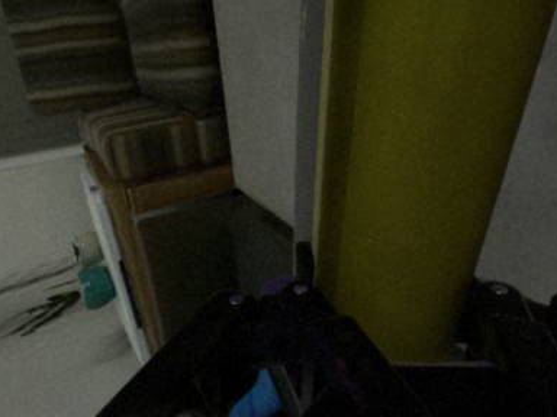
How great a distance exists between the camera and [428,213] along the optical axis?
102mm

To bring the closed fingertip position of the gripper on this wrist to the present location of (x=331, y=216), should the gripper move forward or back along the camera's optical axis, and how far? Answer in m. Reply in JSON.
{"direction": "back", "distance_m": 0.058}

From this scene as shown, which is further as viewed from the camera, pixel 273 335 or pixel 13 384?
pixel 13 384

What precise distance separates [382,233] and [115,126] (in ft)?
3.49

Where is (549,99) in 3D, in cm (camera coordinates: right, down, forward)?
(16.9, -6.8, 26.0)

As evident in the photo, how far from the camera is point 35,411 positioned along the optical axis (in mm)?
1417

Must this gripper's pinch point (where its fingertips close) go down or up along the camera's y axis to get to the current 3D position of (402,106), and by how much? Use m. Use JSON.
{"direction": "up", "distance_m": 0.044}

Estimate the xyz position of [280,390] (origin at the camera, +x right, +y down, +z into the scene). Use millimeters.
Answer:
(5, 443, 1009)

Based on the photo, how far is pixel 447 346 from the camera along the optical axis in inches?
5.19

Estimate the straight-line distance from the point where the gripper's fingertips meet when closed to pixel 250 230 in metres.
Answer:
0.81

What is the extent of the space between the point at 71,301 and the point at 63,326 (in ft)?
2.17

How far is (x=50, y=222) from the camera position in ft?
5.80

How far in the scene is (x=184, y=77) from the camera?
1011 millimetres

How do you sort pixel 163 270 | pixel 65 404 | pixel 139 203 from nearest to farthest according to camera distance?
1. pixel 163 270
2. pixel 139 203
3. pixel 65 404

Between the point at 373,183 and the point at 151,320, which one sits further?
the point at 151,320

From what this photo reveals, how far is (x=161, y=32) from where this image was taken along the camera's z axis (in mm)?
996

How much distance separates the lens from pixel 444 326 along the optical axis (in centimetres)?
12.4

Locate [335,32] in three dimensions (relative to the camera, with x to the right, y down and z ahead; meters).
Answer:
(0.012, -0.037, 0.087)

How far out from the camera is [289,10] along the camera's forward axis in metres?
0.48

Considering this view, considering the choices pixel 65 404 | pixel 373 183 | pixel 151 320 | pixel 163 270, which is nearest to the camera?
pixel 373 183

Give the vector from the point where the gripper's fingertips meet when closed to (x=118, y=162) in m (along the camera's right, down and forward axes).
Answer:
(-0.416, -0.130, 0.813)

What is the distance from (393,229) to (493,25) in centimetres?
5.0

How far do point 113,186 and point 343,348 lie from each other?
1.04 metres

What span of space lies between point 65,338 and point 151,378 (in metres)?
1.95

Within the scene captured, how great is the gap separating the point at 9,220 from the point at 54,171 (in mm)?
268

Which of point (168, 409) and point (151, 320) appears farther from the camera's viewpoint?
point (151, 320)

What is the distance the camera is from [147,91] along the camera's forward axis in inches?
49.96
